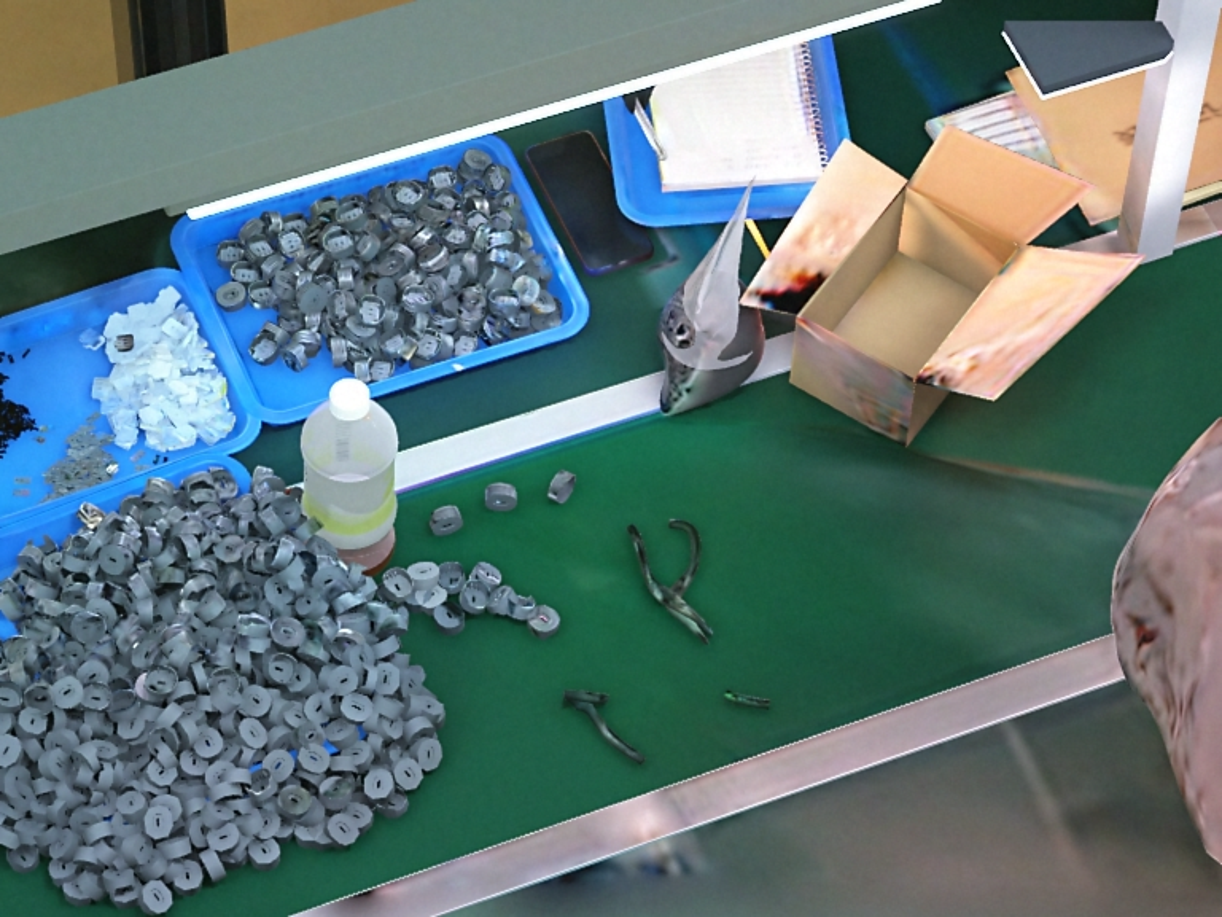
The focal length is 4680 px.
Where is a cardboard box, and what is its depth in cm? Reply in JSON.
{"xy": [936, 260], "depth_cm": 431.6}
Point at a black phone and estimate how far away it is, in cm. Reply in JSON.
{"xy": [573, 187], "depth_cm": 437.6}
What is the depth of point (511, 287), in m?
4.267
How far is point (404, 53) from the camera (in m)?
3.067
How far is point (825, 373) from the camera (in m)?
4.210
